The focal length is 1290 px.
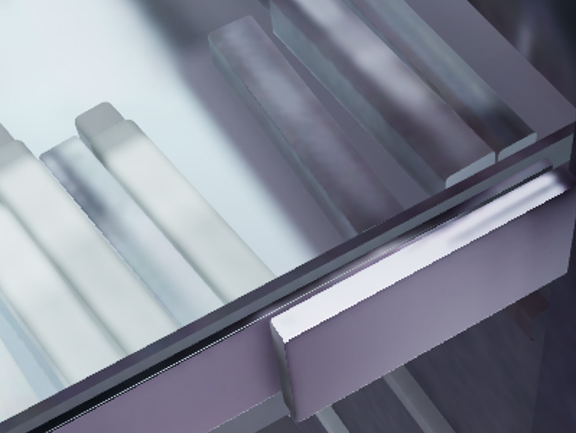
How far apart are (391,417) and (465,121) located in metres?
0.250

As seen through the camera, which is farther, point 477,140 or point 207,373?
point 477,140

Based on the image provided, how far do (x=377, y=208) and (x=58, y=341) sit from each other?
96 millimetres

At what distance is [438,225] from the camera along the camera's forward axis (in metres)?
0.318

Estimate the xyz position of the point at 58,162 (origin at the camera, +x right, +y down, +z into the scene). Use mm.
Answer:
(-68, -16, 390)

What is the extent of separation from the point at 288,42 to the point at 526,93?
0.260ft

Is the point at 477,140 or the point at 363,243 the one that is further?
the point at 477,140

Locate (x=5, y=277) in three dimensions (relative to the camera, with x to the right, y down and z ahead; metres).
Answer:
(-0.079, 0.017, 0.362)

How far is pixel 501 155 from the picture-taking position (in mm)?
380

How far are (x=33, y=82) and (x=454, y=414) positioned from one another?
21.3cm

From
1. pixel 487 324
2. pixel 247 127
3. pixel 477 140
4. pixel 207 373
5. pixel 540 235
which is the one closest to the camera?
pixel 207 373

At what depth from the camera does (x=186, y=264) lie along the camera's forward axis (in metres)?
0.362

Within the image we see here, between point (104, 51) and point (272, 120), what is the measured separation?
7.7 centimetres

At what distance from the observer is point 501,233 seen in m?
0.320

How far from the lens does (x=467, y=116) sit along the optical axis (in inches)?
15.25

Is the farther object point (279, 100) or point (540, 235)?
point (279, 100)

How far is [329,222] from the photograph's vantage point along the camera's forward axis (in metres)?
0.385

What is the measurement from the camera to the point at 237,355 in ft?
1.017

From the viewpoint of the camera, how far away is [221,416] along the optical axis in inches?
12.82

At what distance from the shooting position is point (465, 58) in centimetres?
42.2

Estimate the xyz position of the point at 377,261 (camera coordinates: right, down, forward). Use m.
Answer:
(0.022, 0.011, 0.314)

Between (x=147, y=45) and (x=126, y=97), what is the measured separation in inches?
0.94

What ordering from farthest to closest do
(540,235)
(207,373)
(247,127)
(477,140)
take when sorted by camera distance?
(247,127), (477,140), (540,235), (207,373)
